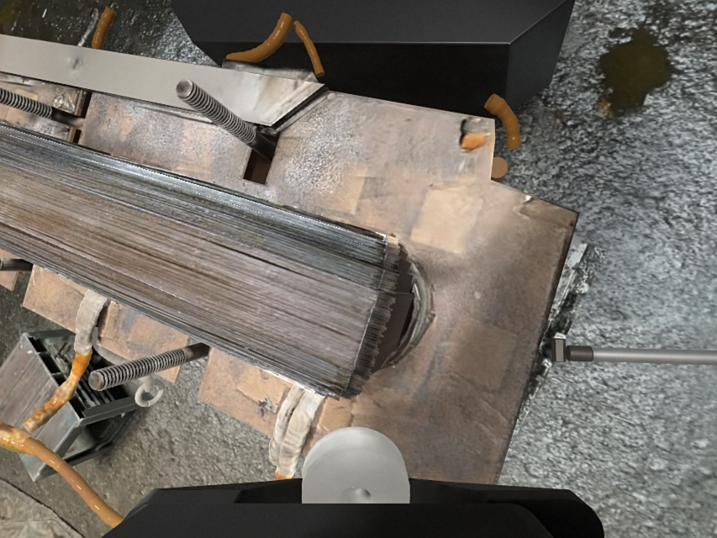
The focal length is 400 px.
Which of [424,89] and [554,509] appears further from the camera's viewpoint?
[424,89]

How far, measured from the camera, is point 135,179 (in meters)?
0.241

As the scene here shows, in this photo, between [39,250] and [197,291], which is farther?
[39,250]

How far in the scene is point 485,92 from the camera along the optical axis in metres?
0.611

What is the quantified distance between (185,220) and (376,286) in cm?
11.3

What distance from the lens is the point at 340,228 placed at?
0.215 metres

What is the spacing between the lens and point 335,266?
0.610ft

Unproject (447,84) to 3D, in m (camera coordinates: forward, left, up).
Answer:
(0.608, -0.133, 0.278)

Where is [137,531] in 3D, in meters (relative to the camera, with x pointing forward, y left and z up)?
(0.061, 0.034, -0.040)

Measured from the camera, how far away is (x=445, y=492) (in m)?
0.093

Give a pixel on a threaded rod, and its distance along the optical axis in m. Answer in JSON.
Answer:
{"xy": [209, 107], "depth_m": 0.221}

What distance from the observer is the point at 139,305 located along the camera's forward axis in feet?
0.756

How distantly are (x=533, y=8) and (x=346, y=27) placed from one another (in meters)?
0.236

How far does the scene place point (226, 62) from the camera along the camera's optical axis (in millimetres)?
300

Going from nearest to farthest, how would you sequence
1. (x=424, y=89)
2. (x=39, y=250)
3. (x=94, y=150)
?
(x=39, y=250) → (x=94, y=150) → (x=424, y=89)

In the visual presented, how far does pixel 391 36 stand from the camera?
0.532 metres

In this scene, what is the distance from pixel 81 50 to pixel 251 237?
11.35 inches

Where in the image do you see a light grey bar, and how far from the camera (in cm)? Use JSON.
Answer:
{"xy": [230, 87], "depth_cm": 28.8}

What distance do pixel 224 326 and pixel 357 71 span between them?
542 mm
